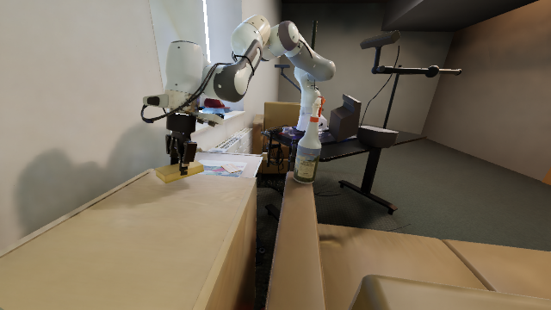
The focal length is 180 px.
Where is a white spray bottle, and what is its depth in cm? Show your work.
Pixel: (310, 165)
Edges: (303, 183), (313, 122)
Size in pixels = √((313 - 303)² + (183 - 122)²) = 62 px
Physical size ≈ 22.6 cm
Depth = focal length × physical size / size in pixels = 180 × 22.6 / 62 = 65.6 cm
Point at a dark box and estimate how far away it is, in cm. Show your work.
Pixel: (337, 126)
Edges: (341, 141), (348, 95)
Size in pixels = √((348 - 341)² + (141 - 95)²) = 47 px
Physical size ≈ 26.6 cm
Depth = focal length × physical size / size in pixels = 180 × 26.6 / 47 = 101.9 cm
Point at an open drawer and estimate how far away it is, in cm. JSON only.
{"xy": [217, 156], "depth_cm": 91.3}
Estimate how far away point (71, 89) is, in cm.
48.1
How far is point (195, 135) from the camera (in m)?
1.096
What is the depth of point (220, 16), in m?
1.739
